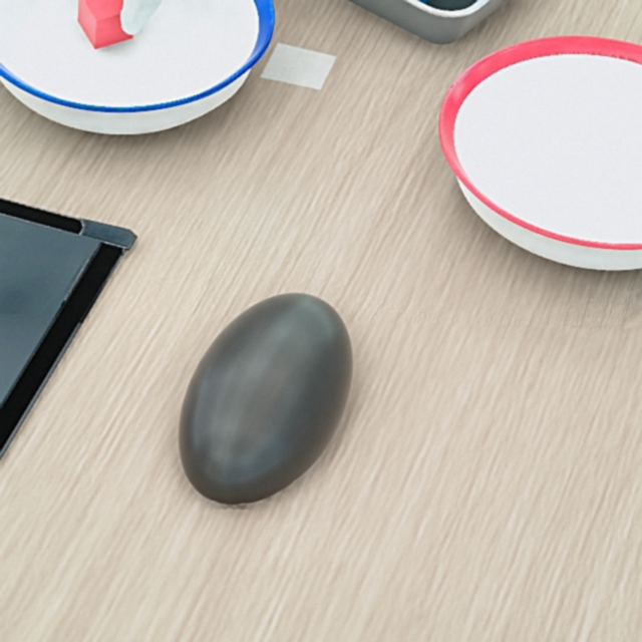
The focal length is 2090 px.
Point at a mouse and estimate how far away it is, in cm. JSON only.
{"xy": [290, 355], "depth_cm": 82.0}
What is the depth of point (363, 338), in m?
0.878
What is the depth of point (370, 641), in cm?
77.0
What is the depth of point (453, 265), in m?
0.912
